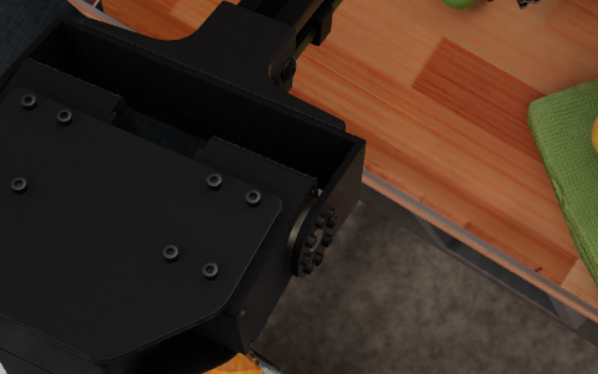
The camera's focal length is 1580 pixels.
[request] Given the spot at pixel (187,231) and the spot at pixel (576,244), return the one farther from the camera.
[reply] the spot at pixel (576,244)
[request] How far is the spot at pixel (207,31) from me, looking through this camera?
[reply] approximately 47.3 cm
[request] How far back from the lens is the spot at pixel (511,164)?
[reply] approximately 78.7 cm
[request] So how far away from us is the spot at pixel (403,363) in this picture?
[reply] approximately 131.2 cm
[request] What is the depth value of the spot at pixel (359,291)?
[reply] approximately 133.3 cm
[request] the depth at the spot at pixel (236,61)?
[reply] approximately 46.5 cm
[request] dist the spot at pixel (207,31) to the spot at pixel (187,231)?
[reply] approximately 7.8 cm
